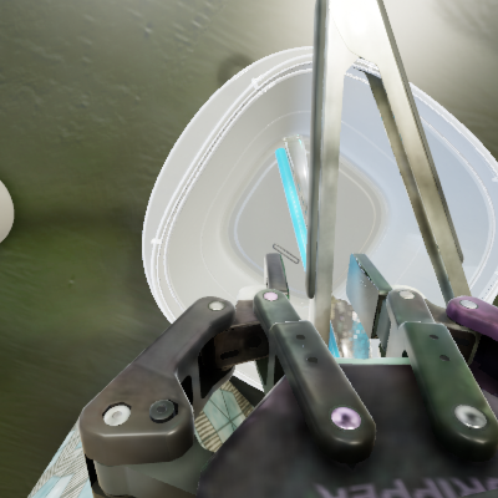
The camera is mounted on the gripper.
### For a straight-on approach to the blue rod at (289, 178), what lateral and vertical repositioning does the gripper need first, in cm?
0.3 cm to the left; 2.9 cm up.

### remaining TCP advance to the spot at pixel (123, 110), in cm?
About 10.1 cm.

### If I wanted my jaws lined up with the spot at pixel (101, 75), how far would I slide sideways, in cm?
11.7 cm to the left.

